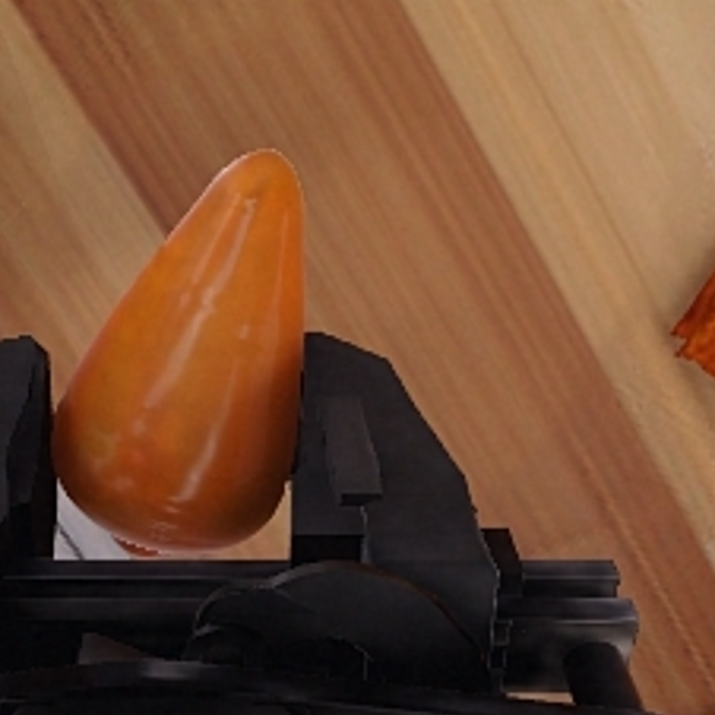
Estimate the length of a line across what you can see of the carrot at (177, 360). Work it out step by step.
True span ≈ 4.1 cm
Endpoints: (177, 228), (177, 553)
Span in the image = 553 - 228 = 325 px
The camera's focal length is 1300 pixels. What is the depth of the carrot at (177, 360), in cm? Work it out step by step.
Depth = focal length × true span / span in the image = 1300 × 4.1 / 325 = 16.4 cm
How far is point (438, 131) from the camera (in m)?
0.221
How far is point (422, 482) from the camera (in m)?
0.142
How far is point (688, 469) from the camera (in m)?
0.238
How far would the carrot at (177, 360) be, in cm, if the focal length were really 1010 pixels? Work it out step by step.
Depth = focal length × true span / span in the image = 1010 × 4.1 / 325 = 12.7 cm
